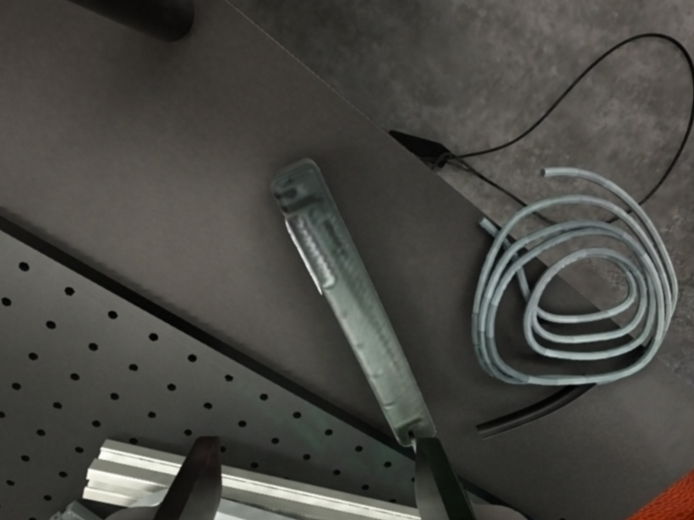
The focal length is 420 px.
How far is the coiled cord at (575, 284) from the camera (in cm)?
25.2
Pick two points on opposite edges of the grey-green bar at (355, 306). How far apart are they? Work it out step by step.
Physical span ≈ 2.4 cm
Edge pixels: (336, 316), (378, 296)
Span in the image = √((378 - 336)² + (316 - 296)²) = 47 px
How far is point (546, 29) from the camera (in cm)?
87.4
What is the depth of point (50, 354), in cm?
24.8
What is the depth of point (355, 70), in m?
0.886
